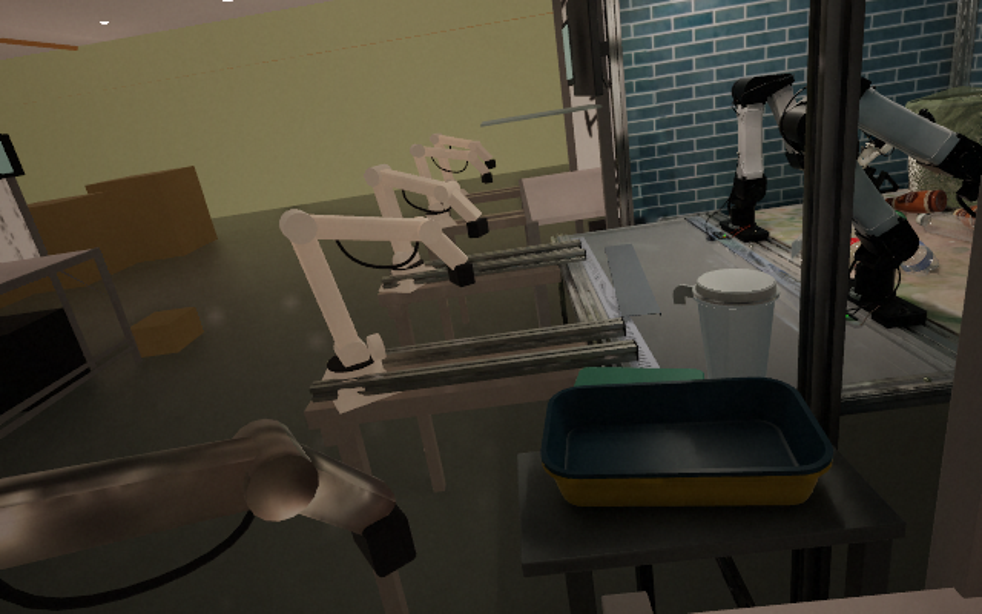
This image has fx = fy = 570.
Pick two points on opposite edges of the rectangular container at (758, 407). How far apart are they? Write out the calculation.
Physical span ≈ 32.3 cm
Opposite edges: (543, 430), (820, 425)
Span in the image = √((820 − 543)² + (430 − 425)²) = 277 px
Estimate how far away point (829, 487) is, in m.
0.651
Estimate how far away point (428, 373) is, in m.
1.023
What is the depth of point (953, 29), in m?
1.733
